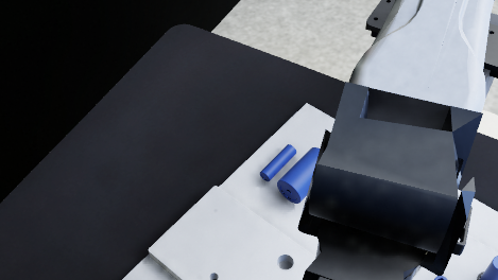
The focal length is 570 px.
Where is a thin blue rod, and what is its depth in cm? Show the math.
Position in the image: (281, 158)
Edges: (262, 178), (294, 146)
Size in the image = sqrt((294 - 262)^2 + (178 - 146)^2) = 45 px
True size ≈ 5.2 cm
Depth = focal length * true size / size in the image = 570 * 5.2 / 45 = 65.9 cm
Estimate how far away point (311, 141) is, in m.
0.664
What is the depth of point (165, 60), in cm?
77.6
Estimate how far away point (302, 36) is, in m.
2.007
